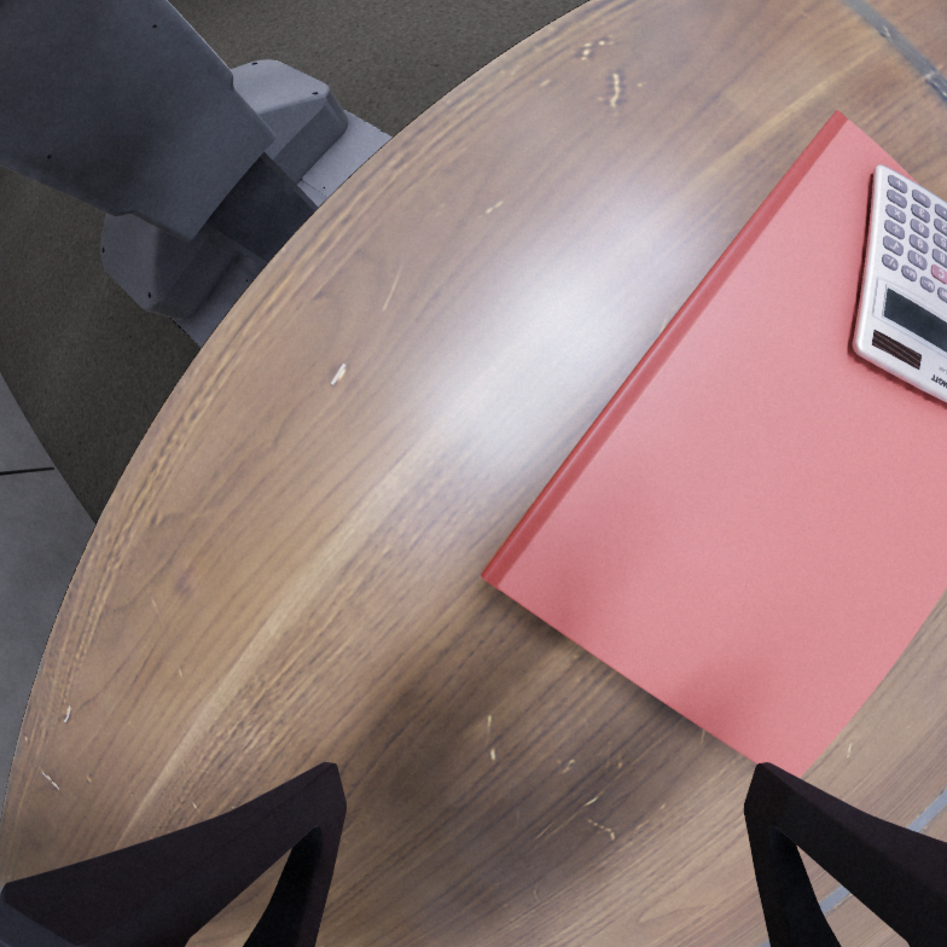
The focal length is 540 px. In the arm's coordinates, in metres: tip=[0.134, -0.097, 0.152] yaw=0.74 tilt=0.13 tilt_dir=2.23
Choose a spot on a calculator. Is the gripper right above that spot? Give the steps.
Calculator: pixel (912, 274)
Where the gripper would land: (541, 622)
Gap right in the picture ≈ 0.136 m
Gap up in the picture ≈ 0.146 m
Picture right, in the arm's axes = (cos(yaw), sin(yaw)) = (cos(0.74), sin(0.74)) = (0.738, 0.674)
Picture up, in the arm's axes = (-sin(yaw), cos(yaw)) = (-0.674, 0.738)
Move = gap right × picture right + gap up × picture up = 0.136 × (0.738, 0.674) + 0.146 × (-0.674, 0.738) = (0.002, 0.199) m
New position = tip + move = (0.134, -0.097) + (0.002, 0.199) = (0.136, 0.102) m
Distance to move = √(0.002² + 0.199²) = 0.199 m
Lined up (within 0.02 m)? 0.199 ≥ 0.02, so no
